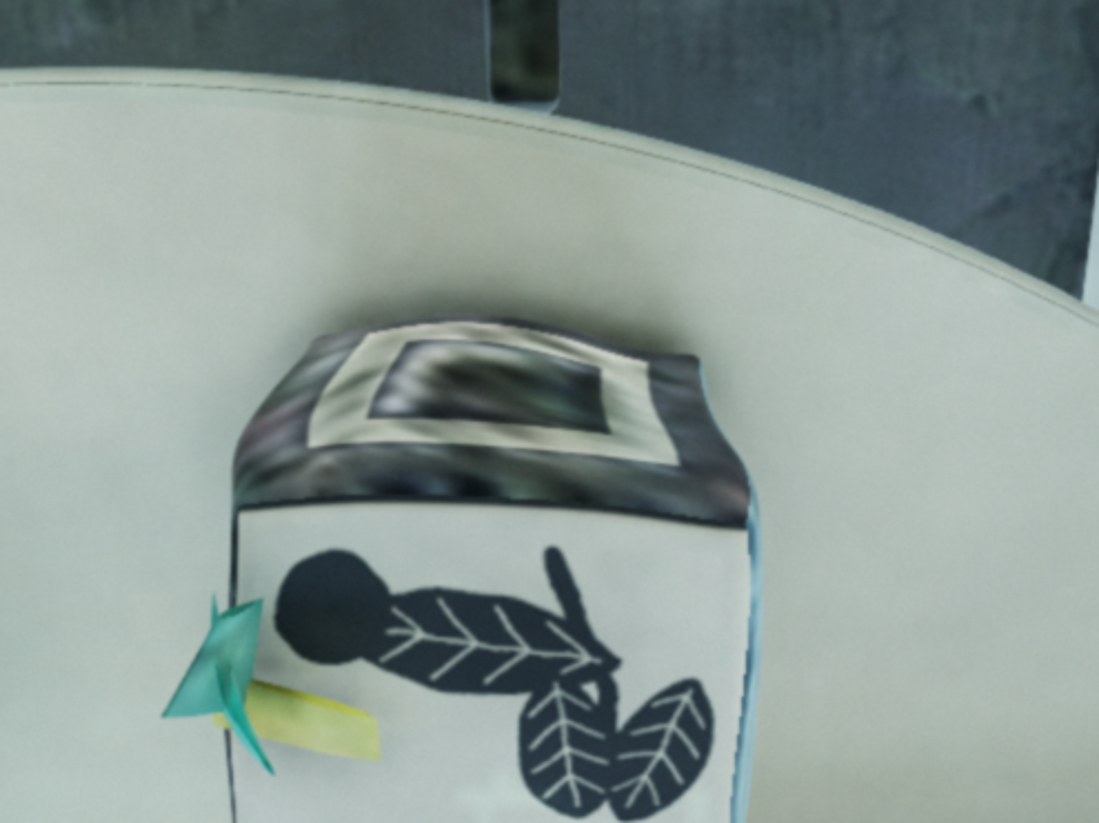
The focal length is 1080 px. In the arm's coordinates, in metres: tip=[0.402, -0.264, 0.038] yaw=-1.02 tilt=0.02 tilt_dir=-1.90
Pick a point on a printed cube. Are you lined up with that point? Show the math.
Printed cube: pixel (505, 582)
Where the gripper would land: (499, 751)
Offset right in the image ≈ 0.000 m
Offset up in the image ≈ 0.027 m
Image right, in the arm's axes = (cos(yaw), sin(yaw)) = (cos(-1.02), sin(-1.02)) = (0.523, -0.852)
Image up, in the arm's axes = (-sin(yaw), cos(yaw)) = (0.852, 0.523)
Move = offset right × image right + offset up × image up = 0.000 × (0.523, -0.852) + 0.027 × (0.852, 0.523) = (0.023, 0.014) m
Goal = tip + move = (0.402, -0.264) + (0.023, 0.014) = (0.425, -0.250) m
Length of the move = √(0.023² + 0.014²) = 0.027 m
Lined up (within 0.02 m)? 0.027 ≥ 0.02, so no
